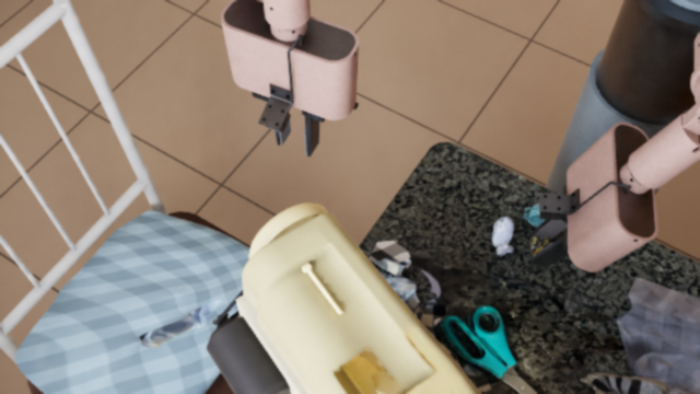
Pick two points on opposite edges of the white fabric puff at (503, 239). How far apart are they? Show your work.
True size ≈ 5.2 cm
Endpoints: (503, 216), (503, 255)
Apparent size = 255 − 216 = 39 px
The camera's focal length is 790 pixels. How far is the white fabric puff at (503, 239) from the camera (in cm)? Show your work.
Distance = focal length × true size / apparent size = 790 × 5.2 / 39 = 105.3 cm
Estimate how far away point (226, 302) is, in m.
1.203
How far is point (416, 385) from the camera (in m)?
0.653
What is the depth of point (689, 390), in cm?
93.8
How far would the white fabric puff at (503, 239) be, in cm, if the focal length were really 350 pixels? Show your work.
Distance = focal length × true size / apparent size = 350 × 5.2 / 39 = 46.7 cm
